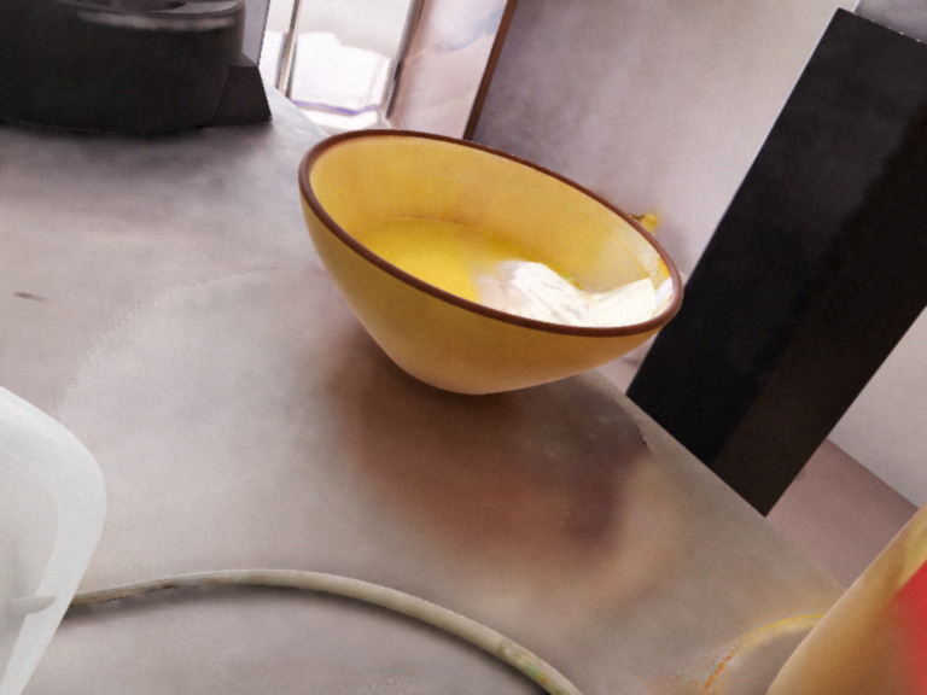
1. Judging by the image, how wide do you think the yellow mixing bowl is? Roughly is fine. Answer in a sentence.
The real width of the yellow mixing bowl is roughly 15 centimeters.
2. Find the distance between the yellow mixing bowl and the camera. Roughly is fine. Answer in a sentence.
The distance between the lens and the yellow mixing bowl is 43 centimeters.
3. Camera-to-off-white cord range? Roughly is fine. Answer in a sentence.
The camera sees the off-white cord at a depth of 25 centimeters.
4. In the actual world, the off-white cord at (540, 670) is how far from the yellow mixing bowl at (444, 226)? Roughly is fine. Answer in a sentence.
Taking depth into account, the off-white cord at (540, 670) and the yellow mixing bowl at (444, 226) are 25 centimeters apart.
